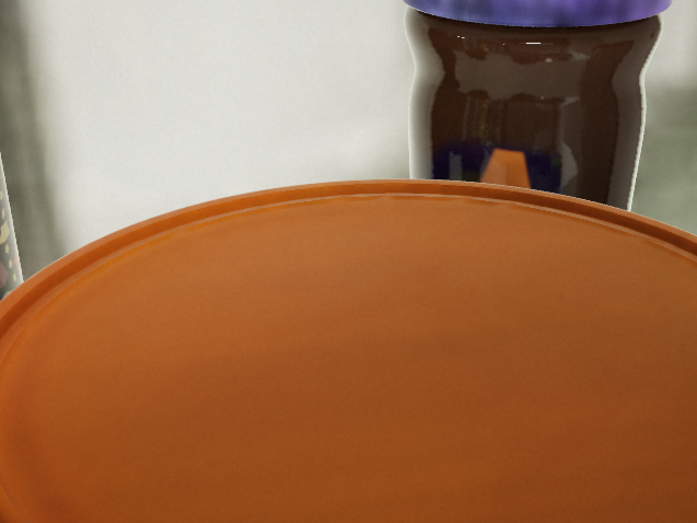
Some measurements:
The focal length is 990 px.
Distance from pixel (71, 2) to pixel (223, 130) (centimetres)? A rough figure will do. Approximately 6cm.
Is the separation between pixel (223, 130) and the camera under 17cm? No
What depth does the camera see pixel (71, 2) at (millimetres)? About 299mm.
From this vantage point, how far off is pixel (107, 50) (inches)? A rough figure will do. 12in from the camera.
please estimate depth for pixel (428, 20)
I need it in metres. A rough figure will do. 0.24m or so.
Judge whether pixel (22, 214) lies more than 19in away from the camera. No
